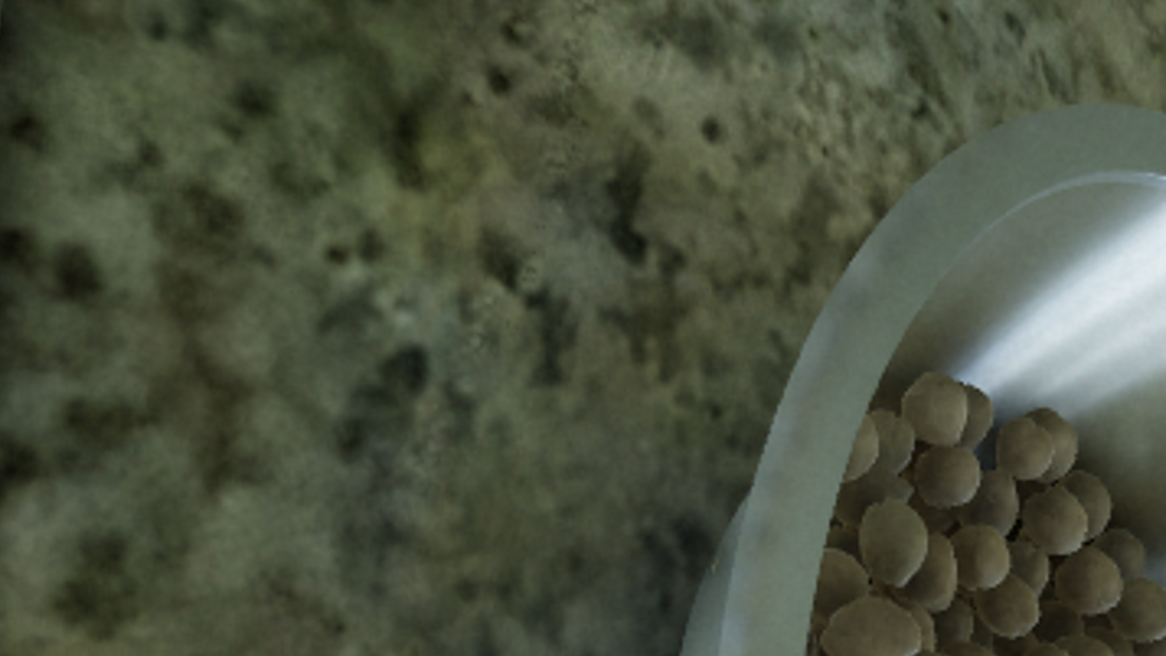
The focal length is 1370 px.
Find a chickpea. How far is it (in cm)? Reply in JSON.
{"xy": [929, 416], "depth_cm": 16.8}
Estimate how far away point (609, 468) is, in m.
0.156
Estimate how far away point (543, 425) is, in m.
0.151
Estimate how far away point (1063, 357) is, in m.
0.181
